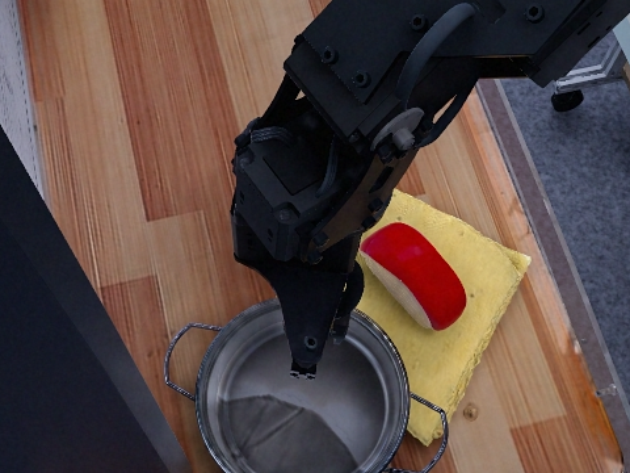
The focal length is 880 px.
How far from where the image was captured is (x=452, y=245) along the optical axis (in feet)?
1.52

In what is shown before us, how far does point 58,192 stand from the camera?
1.571 feet

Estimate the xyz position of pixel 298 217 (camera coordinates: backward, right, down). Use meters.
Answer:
(-0.273, -0.005, -0.006)

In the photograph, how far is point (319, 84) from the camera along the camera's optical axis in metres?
0.25

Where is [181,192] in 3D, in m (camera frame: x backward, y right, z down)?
(-0.481, -0.073, -0.024)

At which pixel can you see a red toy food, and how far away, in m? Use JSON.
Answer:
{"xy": [406, 247], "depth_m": 0.429}

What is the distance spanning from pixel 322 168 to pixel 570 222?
0.93 meters

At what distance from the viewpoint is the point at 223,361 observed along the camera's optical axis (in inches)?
16.77

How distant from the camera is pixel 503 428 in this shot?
1.416 ft

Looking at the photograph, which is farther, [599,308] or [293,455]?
[599,308]

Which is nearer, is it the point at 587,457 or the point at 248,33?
the point at 587,457

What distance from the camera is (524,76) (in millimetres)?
251

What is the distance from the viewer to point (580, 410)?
0.44 metres

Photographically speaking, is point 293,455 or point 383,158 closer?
point 383,158

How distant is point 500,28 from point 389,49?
0.100 ft

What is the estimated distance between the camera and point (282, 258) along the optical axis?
11.65 inches

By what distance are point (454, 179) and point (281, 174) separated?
232 mm

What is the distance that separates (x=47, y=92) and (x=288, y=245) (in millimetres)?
276
